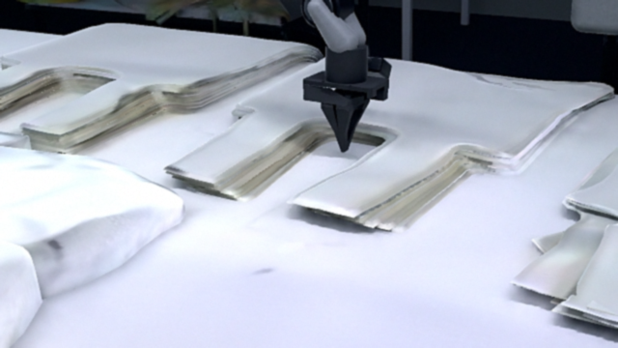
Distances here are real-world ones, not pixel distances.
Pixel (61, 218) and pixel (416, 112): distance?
Around 0.58 metres.

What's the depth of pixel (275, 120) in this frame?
Around 1.36 metres.

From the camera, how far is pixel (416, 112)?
Around 1.38 metres.

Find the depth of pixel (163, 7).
Around 2.94 metres.

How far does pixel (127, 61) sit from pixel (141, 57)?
Around 0.03 metres.

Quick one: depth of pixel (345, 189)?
Around 1.12 metres.

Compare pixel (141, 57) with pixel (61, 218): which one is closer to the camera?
Pixel (61, 218).

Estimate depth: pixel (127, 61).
Around 1.65 metres.

